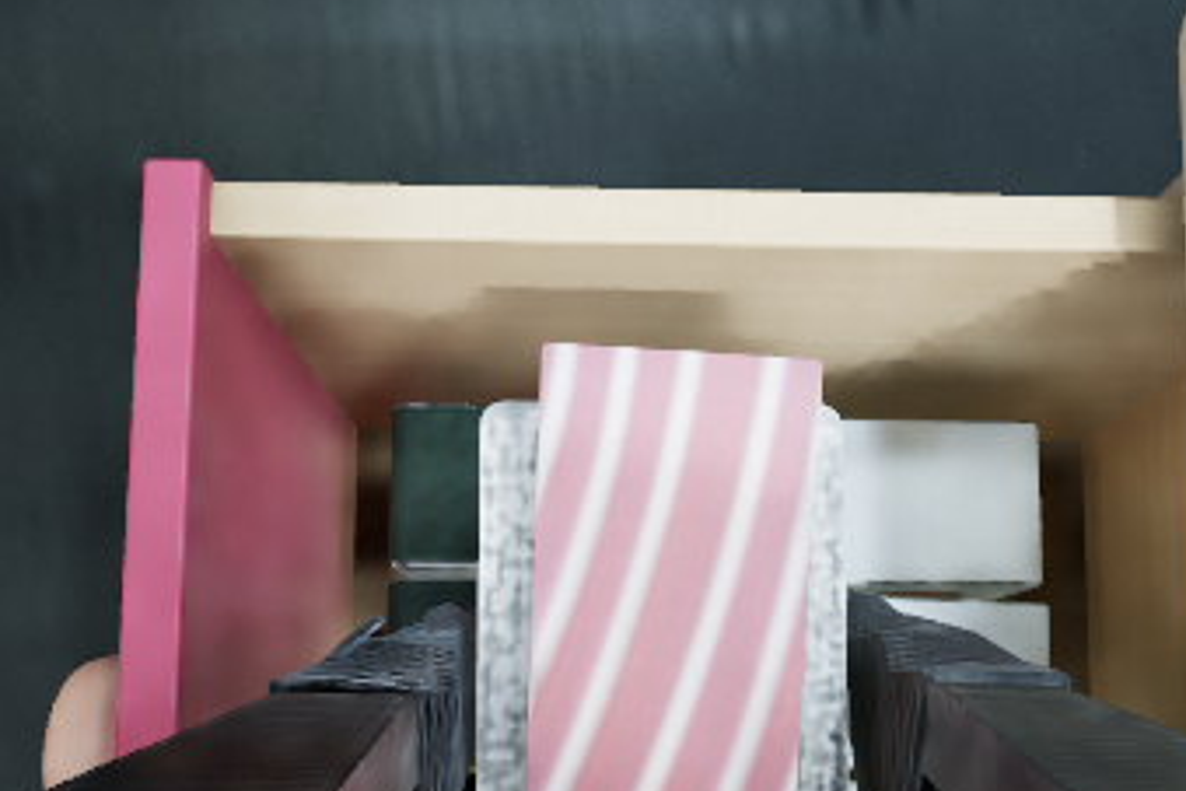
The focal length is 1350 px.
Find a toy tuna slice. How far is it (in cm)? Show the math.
Pixel: (652, 607)
Opposite edges: (525, 772), (797, 783)
Apparent span = sqrt((797 - 525)^2 + (783 - 772)^2) = 272 px
Actual span ≈ 2.4 cm
Depth = focal length * actual span / apparent span = 1350 * 2.4 / 272 = 11.9 cm
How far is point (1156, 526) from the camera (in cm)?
18.1
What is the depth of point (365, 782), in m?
0.100
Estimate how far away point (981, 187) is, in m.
0.232
